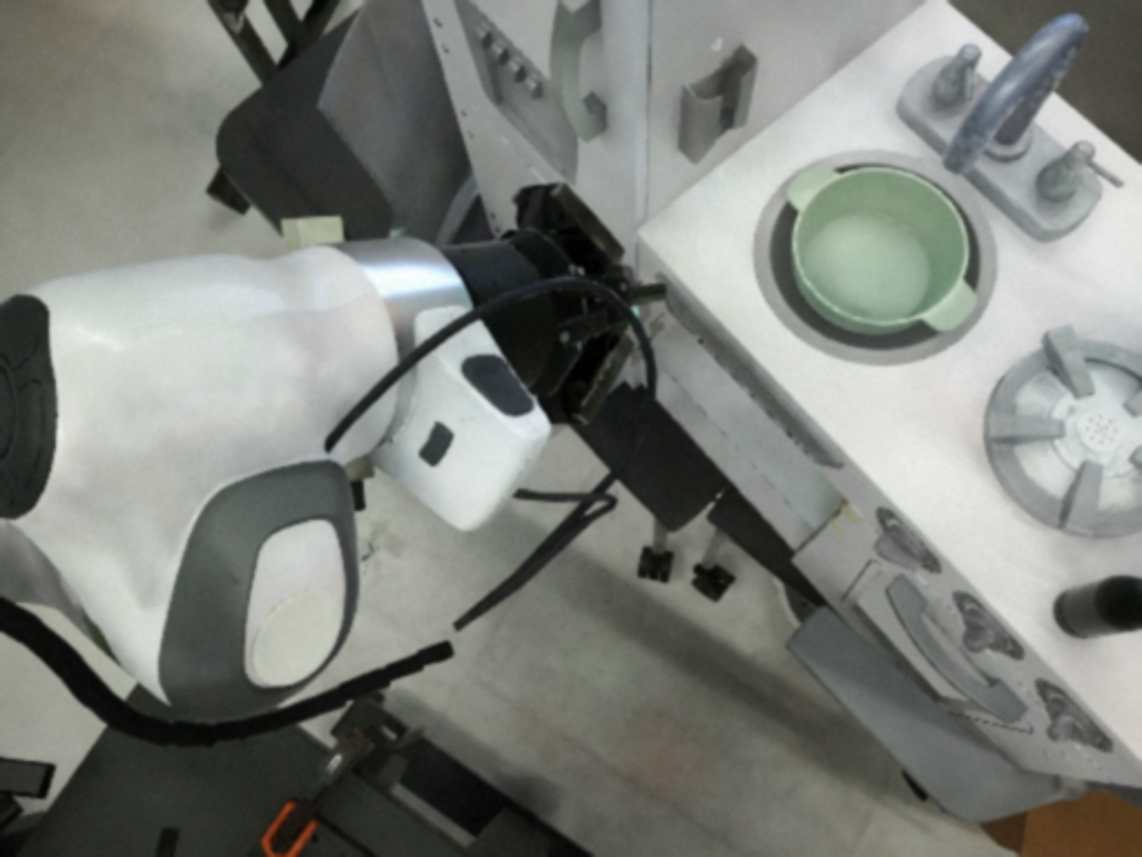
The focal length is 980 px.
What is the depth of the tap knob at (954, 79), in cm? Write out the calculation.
True size: about 4.2 cm
Opposite edges: (950, 107), (960, 49)
Apparent size = sqrt((960 - 950)^2 + (107 - 49)^2) = 59 px
Distance from the camera = focal length * true size / apparent size = 980 * 4.2 / 59 = 69.8 cm
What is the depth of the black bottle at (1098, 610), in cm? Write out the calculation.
True size: about 3.3 cm
Opposite edges: (1094, 580), (1103, 635)
Apparent size = sqrt((1103 - 1094)^2 + (635 - 580)^2) = 56 px
Distance from the camera = focal length * true size / apparent size = 980 * 3.3 / 56 = 57.8 cm
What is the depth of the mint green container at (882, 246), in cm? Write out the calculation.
True size: about 11.9 cm
Opposite edges: (792, 251), (967, 245)
Apparent size = sqrt((967 - 792)^2 + (251 - 245)^2) = 175 px
Distance from the camera = focal length * true size / apparent size = 980 * 11.9 / 175 = 66.6 cm
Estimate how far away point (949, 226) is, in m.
0.696
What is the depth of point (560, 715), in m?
1.475
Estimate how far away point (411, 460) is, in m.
0.408
